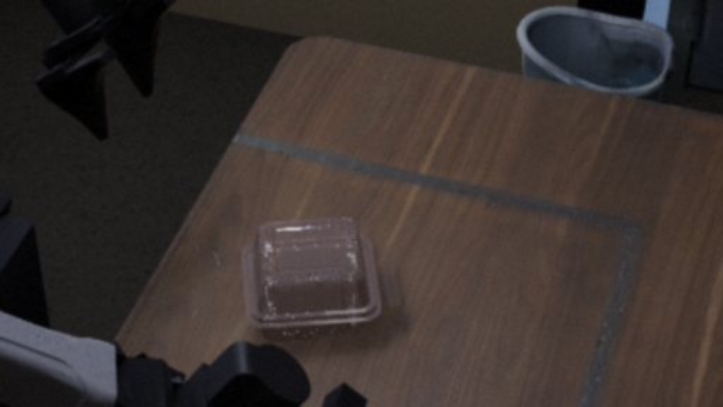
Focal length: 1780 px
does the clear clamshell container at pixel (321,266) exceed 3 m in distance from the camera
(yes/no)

no

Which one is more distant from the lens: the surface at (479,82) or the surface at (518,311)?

surface at (479,82)

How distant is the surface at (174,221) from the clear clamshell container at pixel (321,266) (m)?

1.51

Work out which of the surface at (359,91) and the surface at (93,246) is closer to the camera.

surface at (359,91)

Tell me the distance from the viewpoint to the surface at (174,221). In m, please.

3.21

